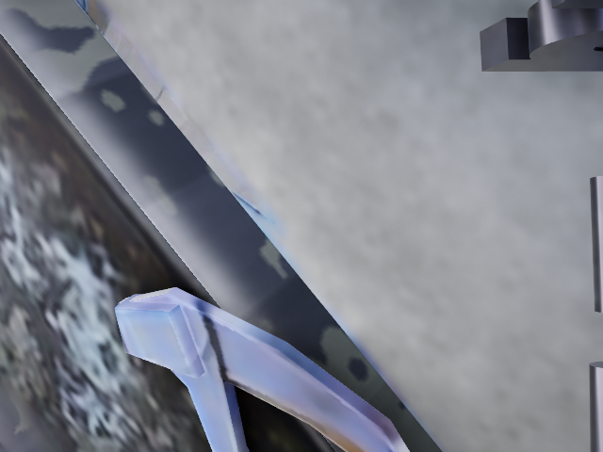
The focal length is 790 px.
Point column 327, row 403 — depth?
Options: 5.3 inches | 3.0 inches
5.3 inches

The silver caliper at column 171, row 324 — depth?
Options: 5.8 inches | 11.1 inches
5.8 inches

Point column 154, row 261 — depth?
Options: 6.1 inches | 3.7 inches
6.1 inches

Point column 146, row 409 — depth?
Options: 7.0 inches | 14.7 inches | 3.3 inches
7.0 inches

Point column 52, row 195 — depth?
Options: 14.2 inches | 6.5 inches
6.5 inches

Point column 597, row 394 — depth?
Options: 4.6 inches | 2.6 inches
4.6 inches

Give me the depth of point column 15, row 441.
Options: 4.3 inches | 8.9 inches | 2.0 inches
8.9 inches

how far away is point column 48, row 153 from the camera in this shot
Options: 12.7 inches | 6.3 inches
6.3 inches

